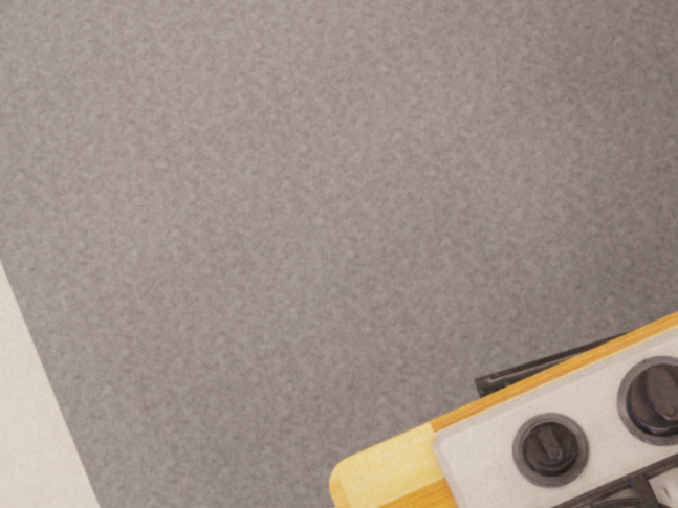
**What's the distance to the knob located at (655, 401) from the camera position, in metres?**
About 1.73 m

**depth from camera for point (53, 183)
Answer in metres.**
About 2.41 m

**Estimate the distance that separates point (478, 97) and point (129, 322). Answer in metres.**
About 0.36 m

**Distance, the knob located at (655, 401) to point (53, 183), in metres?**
About 0.83 m

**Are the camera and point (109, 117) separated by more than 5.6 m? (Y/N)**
N

